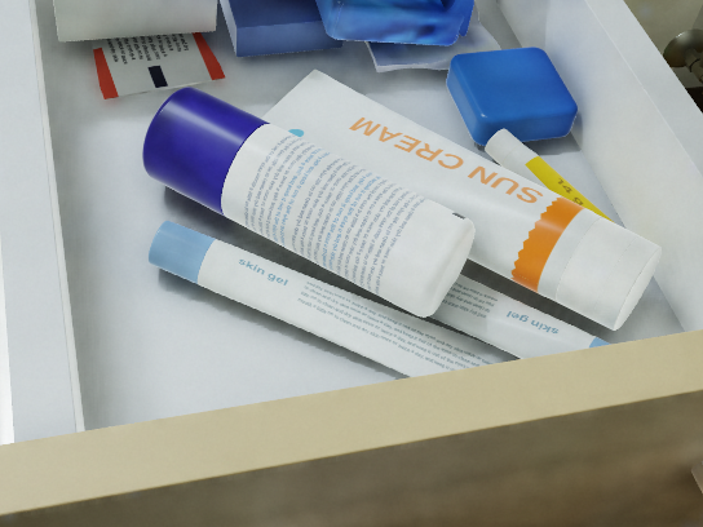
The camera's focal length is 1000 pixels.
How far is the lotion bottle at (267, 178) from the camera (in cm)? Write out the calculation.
True size ≈ 12.1 cm
Edge pixels: (151, 121), (458, 274)
Size in the image = √((458 − 151)² + (274 − 121)²) = 343 px
Distance from the camera = focal length × true size ÷ size in the image = 1000 × 12.1 ÷ 343 = 35.3 cm
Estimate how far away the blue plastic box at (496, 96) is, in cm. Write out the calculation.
True size ≈ 4.7 cm
Edge pixels: (453, 101), (568, 90)
Size in the image = √((568 − 453)² + (101 − 90)²) = 116 px
Distance from the camera = focal length × true size ÷ size in the image = 1000 × 4.7 ÷ 116 = 40.5 cm
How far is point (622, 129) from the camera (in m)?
0.381
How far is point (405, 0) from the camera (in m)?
0.420
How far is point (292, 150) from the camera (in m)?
0.345
